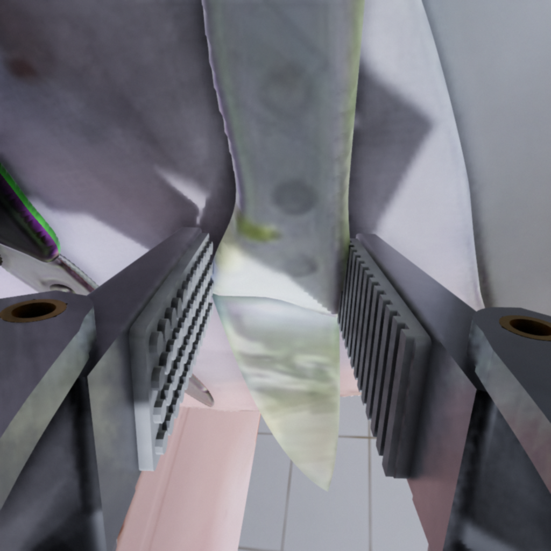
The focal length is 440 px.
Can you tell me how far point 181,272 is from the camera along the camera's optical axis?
75mm

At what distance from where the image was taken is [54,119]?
0.319 feet

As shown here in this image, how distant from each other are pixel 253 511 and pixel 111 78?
1499mm

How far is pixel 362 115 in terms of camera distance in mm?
90

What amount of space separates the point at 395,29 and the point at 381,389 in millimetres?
62

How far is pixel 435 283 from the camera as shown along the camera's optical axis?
0.071 meters

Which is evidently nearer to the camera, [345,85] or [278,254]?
[345,85]

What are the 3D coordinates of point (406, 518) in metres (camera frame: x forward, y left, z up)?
(1.263, -0.377, -0.700)

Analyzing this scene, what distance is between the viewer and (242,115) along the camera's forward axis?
7.0 cm

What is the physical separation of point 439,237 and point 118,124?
81 millimetres

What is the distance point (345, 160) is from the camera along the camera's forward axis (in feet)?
0.254

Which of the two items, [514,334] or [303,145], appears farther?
[303,145]

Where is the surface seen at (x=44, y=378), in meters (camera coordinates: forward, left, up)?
(0.033, 0.017, -0.008)

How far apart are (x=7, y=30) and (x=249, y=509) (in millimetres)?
1511

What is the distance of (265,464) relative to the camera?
1.464 m

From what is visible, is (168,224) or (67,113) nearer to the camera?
(67,113)

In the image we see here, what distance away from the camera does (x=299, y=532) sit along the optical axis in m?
1.300
